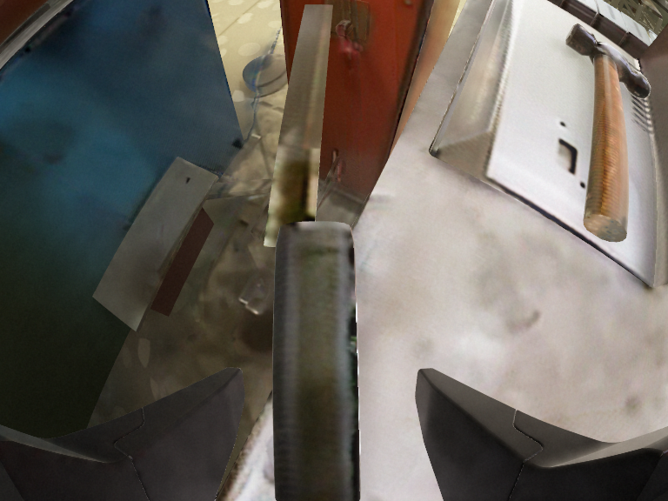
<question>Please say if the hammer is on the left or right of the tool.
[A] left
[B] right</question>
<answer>[B]</answer>
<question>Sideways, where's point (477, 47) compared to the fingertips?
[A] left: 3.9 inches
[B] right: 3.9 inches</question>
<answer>[B]</answer>
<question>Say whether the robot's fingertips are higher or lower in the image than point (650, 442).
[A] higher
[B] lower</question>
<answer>[A]</answer>
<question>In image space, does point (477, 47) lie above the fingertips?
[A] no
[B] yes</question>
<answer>[B]</answer>
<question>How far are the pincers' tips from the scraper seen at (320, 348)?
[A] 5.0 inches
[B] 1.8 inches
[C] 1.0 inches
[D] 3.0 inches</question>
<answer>[C]</answer>
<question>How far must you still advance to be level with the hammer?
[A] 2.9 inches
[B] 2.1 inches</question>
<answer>[A]</answer>
